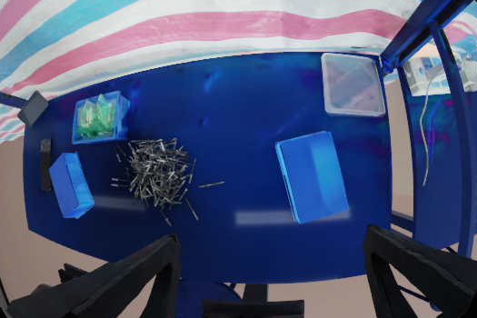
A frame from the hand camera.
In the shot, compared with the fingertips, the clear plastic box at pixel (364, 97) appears higher.
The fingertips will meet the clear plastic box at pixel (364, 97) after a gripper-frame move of 19.5 cm to the right, 3.4 cm up and 31.9 cm forward.
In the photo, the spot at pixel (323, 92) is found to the right of the gripper.
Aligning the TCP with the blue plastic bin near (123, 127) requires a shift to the left.
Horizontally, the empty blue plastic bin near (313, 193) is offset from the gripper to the right.
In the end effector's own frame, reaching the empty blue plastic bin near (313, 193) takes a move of 7.3 cm to the right, 10.6 cm down and 20.7 cm forward.
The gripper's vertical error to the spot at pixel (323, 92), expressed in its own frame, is 3.9 cm up.
